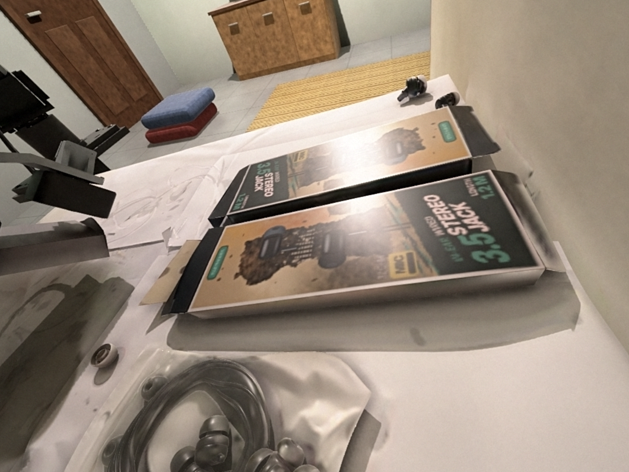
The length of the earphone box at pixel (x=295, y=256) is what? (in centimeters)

23.7 centimetres, roughly.

